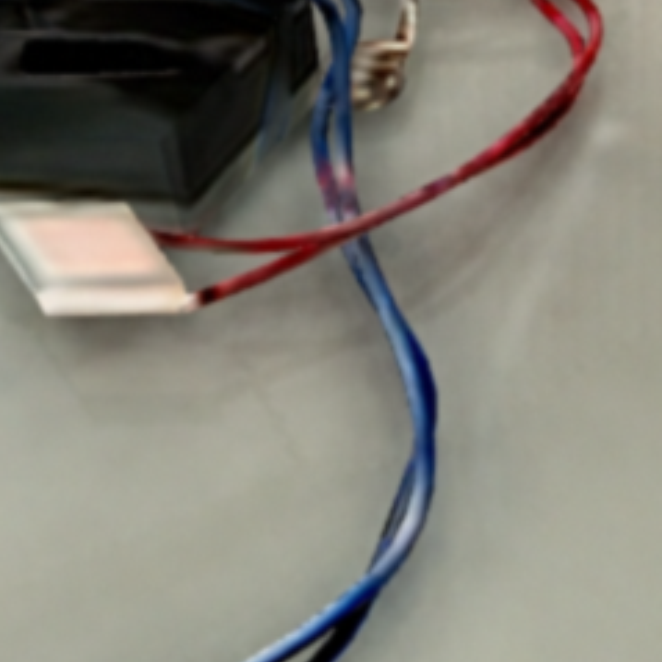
what depth is point 1,547 at
From the lens, point 1,547 is about 14.5 cm away.
What is the distance between point 416,524 and point 1,547, measured point to point?
The real-world distance between point 416,524 and point 1,547 is approximately 4.4 cm.
How much farther from the camera is point 599,20 than point 455,364?
The depth of point 599,20 minus the depth of point 455,364 comes out to 3.1 cm.
What depth does the camera see point 416,524 at?
The scene depth at point 416,524 is 13.3 cm.
Which is at a greater distance from the camera, point 103,619 or point 497,256?
Ranking point 103,619 and point 497,256 by depth, the farther comes out as point 497,256.
Point 198,505 closer than 10 cm to the lens? True or false?
false
How far do you reckon point 497,256 is from point 198,505?
A string stretched from point 497,256 to point 198,505 would measure 4.6 cm.
